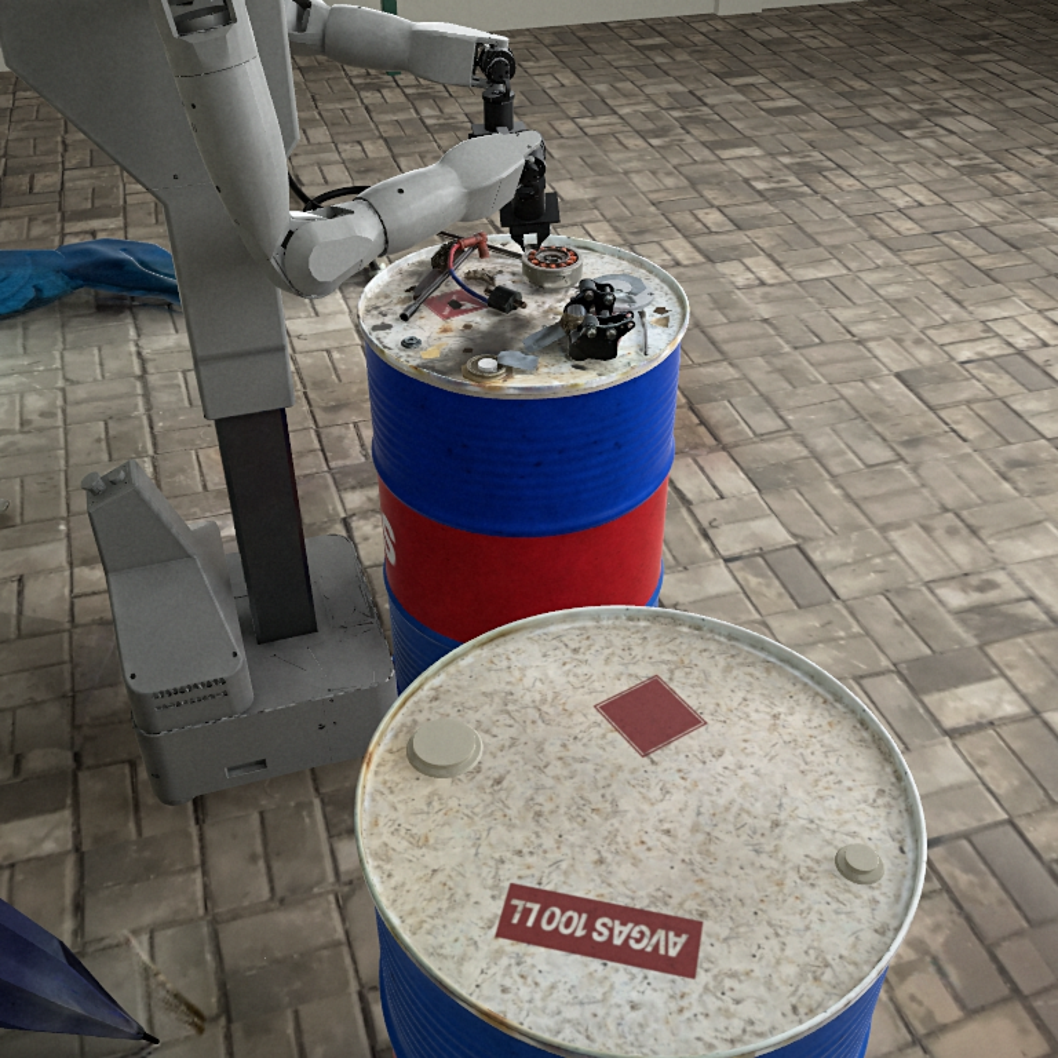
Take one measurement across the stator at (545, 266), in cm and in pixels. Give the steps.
Physical span ≈ 11.2 cm
Endpoints: (522, 266), (582, 266)
Span in the image = 582 − 522 = 60 px
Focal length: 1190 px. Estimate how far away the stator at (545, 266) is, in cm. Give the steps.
Depth = focal length × physical span / span in the image = 1190 × 11.2 / 60 = 222.1 cm
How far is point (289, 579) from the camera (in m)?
2.31
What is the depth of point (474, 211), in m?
1.87
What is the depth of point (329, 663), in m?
2.34
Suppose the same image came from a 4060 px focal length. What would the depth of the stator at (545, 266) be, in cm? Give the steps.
Depth = focal length × physical span / span in the image = 4060 × 11.2 / 60 = 757.9 cm
